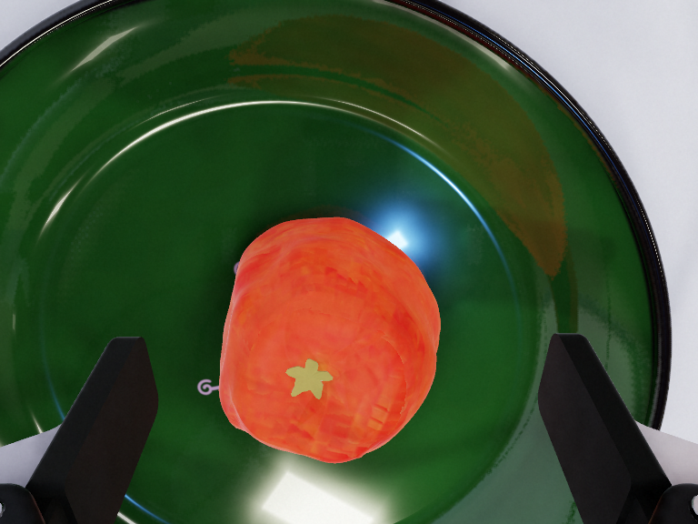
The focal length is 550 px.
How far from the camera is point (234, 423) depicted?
5.67 inches

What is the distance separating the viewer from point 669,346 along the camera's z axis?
15.2cm

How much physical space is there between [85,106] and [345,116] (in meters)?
0.07

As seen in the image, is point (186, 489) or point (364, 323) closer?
point (364, 323)

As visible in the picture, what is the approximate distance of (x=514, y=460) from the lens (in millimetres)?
190

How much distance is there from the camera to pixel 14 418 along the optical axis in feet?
0.60

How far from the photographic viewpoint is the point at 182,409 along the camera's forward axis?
0.625 ft

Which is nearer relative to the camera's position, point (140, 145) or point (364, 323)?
point (364, 323)

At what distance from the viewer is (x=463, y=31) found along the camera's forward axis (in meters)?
0.13

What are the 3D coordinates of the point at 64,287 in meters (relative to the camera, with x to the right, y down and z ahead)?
(-0.092, 0.008, 0.179)

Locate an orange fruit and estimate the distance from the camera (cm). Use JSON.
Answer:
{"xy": [336, 349], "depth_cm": 12.8}

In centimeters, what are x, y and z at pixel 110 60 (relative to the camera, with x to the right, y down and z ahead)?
(-6.2, -5.2, 14.3)

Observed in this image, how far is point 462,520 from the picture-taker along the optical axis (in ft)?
0.64

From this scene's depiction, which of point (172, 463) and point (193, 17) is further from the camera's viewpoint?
point (172, 463)

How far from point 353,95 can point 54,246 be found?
0.342 ft

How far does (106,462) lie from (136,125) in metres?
0.10

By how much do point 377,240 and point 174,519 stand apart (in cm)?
13.0

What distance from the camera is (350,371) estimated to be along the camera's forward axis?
131 millimetres
